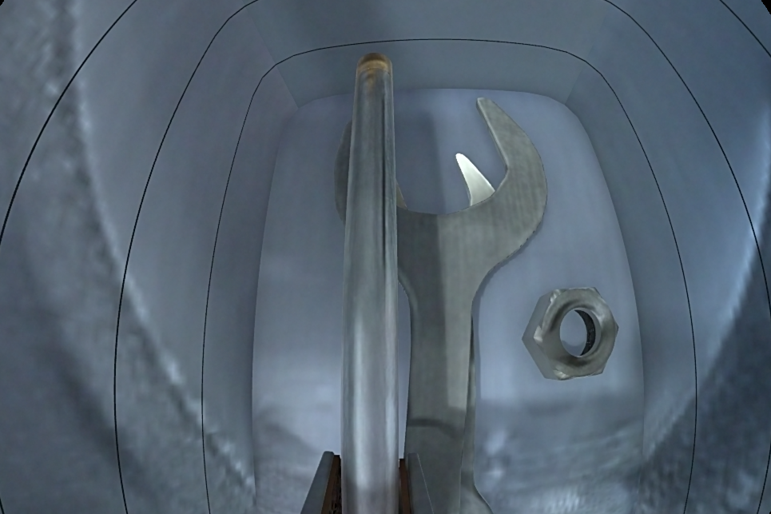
Shift the hand to face the hex nut at column 585, row 365: how much over and up or down?
a. left: 4 inches and down: 1 inch
b. left: 4 inches and up: 1 inch
c. right: 4 inches and down: 1 inch
d. right: 4 inches and up: 1 inch
d
How long is a straight line from the fingertips to the large open-ended wrench at column 431, row 247?
a. 3 inches
b. 5 inches
c. 7 inches
d. 2 inches
b
Robot self-check: advance 0.6 inches in gripper direction; still short of the hex nut at column 585, row 365?
a. No
b. Yes
b
